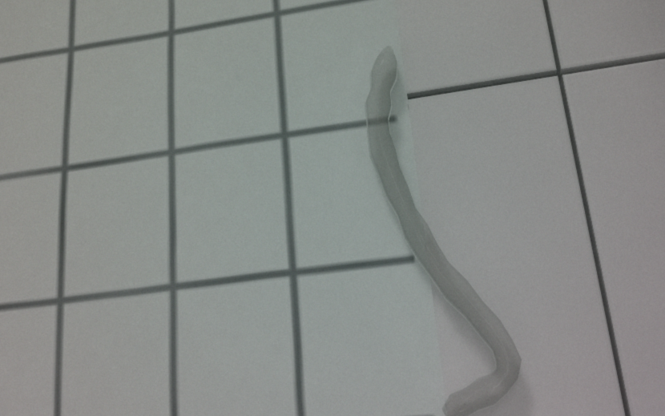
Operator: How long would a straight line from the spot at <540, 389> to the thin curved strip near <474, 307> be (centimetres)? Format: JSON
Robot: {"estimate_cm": 2.9}
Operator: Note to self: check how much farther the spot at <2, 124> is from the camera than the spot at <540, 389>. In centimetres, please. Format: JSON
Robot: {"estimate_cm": 6.0}
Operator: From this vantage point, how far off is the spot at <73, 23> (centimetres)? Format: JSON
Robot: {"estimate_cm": 27.6}
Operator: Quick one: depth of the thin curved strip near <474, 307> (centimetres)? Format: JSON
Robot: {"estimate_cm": 20.9}
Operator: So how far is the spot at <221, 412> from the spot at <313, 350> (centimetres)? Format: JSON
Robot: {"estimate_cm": 3.3}
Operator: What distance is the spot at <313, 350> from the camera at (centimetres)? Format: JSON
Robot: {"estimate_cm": 22.4}
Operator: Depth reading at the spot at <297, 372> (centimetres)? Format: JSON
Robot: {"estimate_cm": 22.3}
